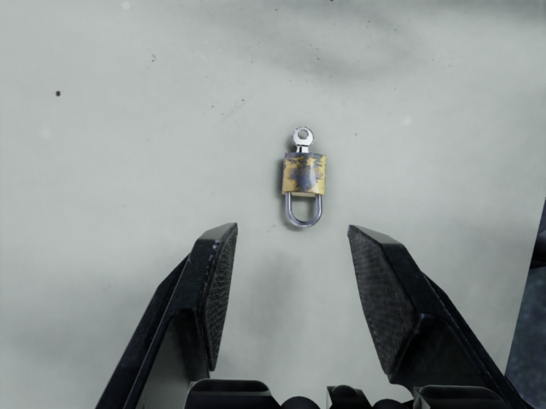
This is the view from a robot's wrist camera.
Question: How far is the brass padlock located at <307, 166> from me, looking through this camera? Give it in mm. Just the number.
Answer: 147

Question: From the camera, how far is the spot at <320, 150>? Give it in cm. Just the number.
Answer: 16.2

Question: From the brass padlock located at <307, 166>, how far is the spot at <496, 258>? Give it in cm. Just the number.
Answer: 12.9

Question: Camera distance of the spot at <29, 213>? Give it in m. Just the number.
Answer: 0.145

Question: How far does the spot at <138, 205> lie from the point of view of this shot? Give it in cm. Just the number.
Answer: 15.0

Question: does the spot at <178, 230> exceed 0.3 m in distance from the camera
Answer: no

